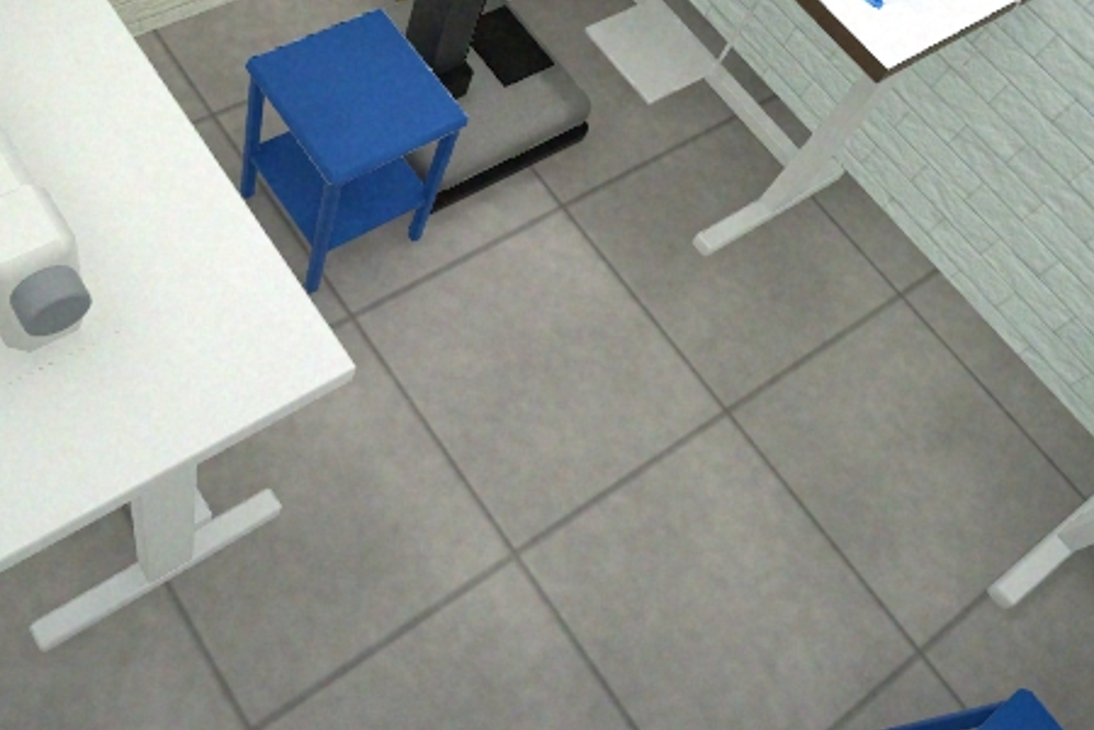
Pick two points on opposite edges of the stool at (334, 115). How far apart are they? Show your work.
Physical size ~ 42.9 cm
Edge pixels: (296, 39), (388, 223)
Size in pixels = sqrt((388 - 296)**2 + (223 - 39)**2) = 206 px
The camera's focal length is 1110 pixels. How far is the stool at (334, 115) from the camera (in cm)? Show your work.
Distance = focal length * physical size / size in pixels = 1110 * 42.9 / 206 = 231.2 cm
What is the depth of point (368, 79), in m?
2.12
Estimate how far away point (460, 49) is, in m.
2.35
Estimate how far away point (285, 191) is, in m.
2.30
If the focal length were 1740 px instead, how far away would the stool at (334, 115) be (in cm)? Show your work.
Distance = focal length * physical size / size in pixels = 1740 * 42.9 / 206 = 362.4 cm
